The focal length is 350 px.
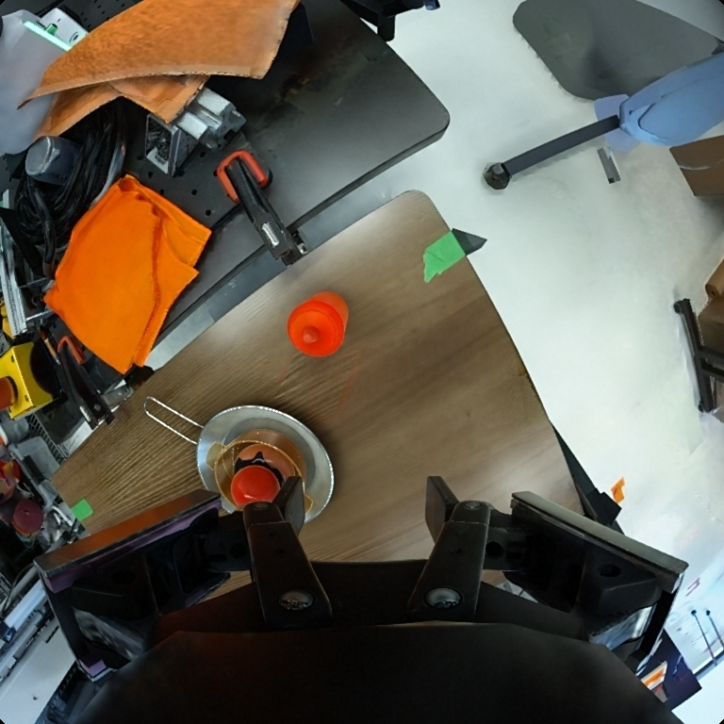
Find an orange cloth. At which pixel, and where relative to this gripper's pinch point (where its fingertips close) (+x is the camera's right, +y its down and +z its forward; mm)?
(137,283), offset (-199, -129, 110)

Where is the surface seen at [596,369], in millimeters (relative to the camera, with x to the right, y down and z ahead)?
(798, 24, 1011)

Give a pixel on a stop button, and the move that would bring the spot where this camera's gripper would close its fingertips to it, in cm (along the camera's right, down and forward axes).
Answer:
(35, 370), offset (-37.8, -5.0, 13.0)

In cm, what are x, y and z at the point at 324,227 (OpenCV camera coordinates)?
(-10.6, -38.1, 94.2)

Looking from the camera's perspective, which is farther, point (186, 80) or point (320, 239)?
point (320, 239)

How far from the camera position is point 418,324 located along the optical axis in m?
0.296

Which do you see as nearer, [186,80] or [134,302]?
[186,80]

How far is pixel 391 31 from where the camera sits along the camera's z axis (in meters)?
0.287

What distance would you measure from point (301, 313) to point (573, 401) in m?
1.141

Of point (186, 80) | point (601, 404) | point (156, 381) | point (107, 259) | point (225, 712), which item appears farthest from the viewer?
point (601, 404)

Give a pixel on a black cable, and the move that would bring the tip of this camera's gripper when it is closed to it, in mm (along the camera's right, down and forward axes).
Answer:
(37, 198), offset (-311, -216, 55)

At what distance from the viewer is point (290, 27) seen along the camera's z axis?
0.196 meters

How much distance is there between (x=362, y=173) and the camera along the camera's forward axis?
262 mm

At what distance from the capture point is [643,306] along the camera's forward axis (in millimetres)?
953

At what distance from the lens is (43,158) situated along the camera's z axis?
0.182 meters

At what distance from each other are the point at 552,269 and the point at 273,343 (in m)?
0.962

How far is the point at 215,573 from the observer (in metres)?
0.092

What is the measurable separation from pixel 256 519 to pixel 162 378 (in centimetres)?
28.2

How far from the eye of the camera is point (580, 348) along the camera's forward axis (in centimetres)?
99.7

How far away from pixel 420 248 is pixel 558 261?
889mm
